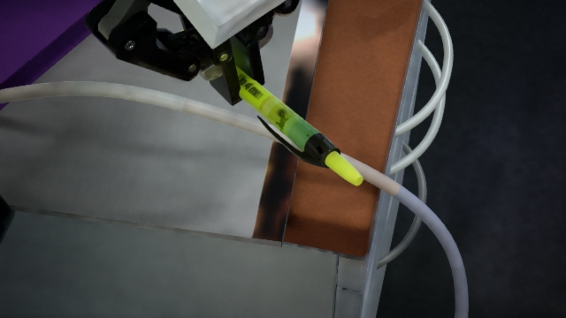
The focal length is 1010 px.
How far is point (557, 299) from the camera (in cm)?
122.2
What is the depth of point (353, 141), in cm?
66.1
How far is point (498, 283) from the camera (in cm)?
123.6
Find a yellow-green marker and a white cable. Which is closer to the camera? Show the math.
Yellow-green marker: at (247, 84), depth ≈ 53.2 cm
White cable: at (218, 117), depth ≈ 61.1 cm
Comparison: 53.2 < 61.1
Closer to the camera: yellow-green marker
